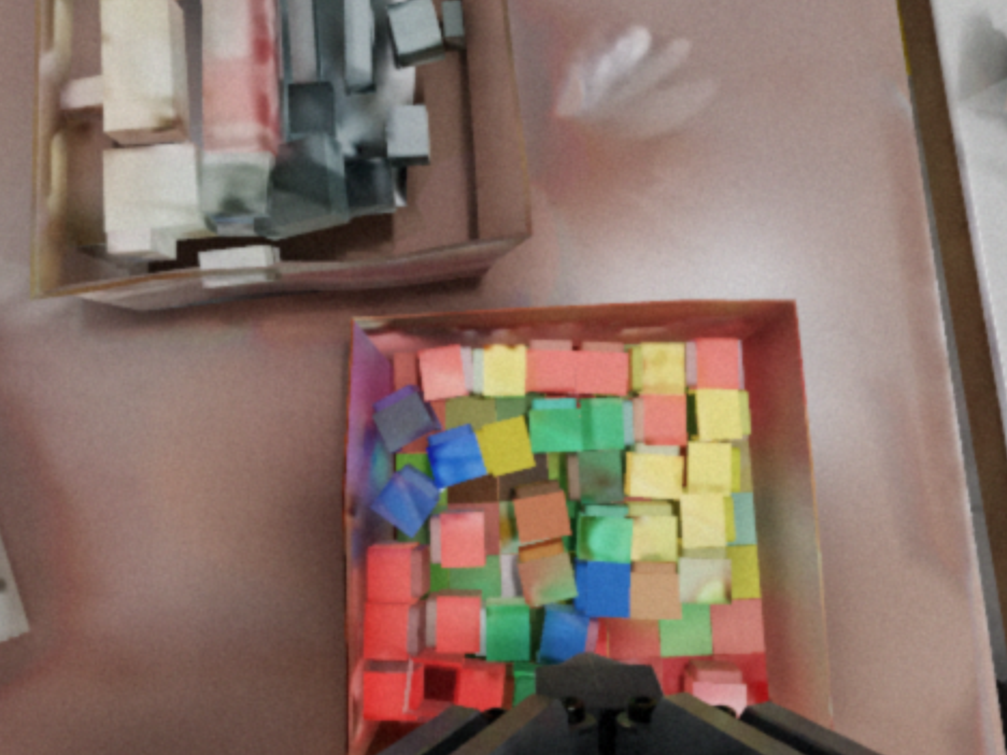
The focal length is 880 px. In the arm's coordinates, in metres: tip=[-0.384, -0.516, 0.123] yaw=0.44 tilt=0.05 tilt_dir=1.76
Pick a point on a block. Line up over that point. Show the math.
Block: at (500, 614)
Spot straight below the gripper: (577, 627)
Error right in the image ≈ -0.022 m
Error up in the image ≈ 0.005 m
Image right, in the arm's axes = (cos(yaw), sin(yaw)) = (cos(0.44), sin(0.44)) = (0.905, 0.426)
Image up, in the arm's axes = (-sin(yaw), cos(yaw)) = (-0.426, 0.905)
Move = error right × image right + error up × image up = -0.022 × (0.905, 0.426) + 0.005 × (-0.426, 0.905) = (-0.022, -0.005) m
Target = tip + move = (-0.384, -0.516) + (-0.022, -0.005) = (-0.406, -0.521) m
Length of the move = √((-0.022)² + (-0.005)²) = 0.023 m
Lined up to begin with (within 0.02 m)? 0.023 ≥ 0.02, so no
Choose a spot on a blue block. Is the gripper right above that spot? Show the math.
Blue block: at (461, 442)
Spot straight below the gripper: (577, 627)
Error right in the image ≈ -0.033 m
Error up in the image ≈ 0.053 m
Image right, in the arm's axes = (cos(yaw), sin(yaw)) = (cos(0.44), sin(0.44)) = (0.905, 0.426)
Image up, in the arm's axes = (-sin(yaw), cos(yaw)) = (-0.426, 0.905)
Move = error right × image right + error up × image up = -0.033 × (0.905, 0.426) + 0.053 × (-0.426, 0.905) = (-0.052, 0.034) m
Target = tip + move = (-0.384, -0.516) + (-0.052, 0.034) = (-0.436, -0.482) m
Length of the move = √((-0.052)² + 0.034²) = 0.062 m
Lined up (within 0.02 m)? 0.062 ≥ 0.02, so no
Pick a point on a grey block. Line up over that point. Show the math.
Grey block: at (409, 24)
Spot straight below the gripper: (577, 627)
Error right in the image ≈ -0.046 m
Error up in the image ≈ 0.173 m
Image right, in the arm's axes = (cos(yaw), sin(yaw)) = (cos(0.44), sin(0.44)) = (0.905, 0.426)
Image up, in the arm's axes = (-sin(yaw), cos(yaw)) = (-0.426, 0.905)
Move = error right × image right + error up × image up = -0.046 × (0.905, 0.426) + 0.173 × (-0.426, 0.905) = (-0.115, 0.137) m
Target = tip + move = (-0.384, -0.516) + (-0.115, 0.137) = (-0.499, -0.379) m
Length of the move = √((-0.115)² + 0.137²) = 0.179 m
Lined up to begin with (within 0.02 m)? 0.179 ≥ 0.02, so no
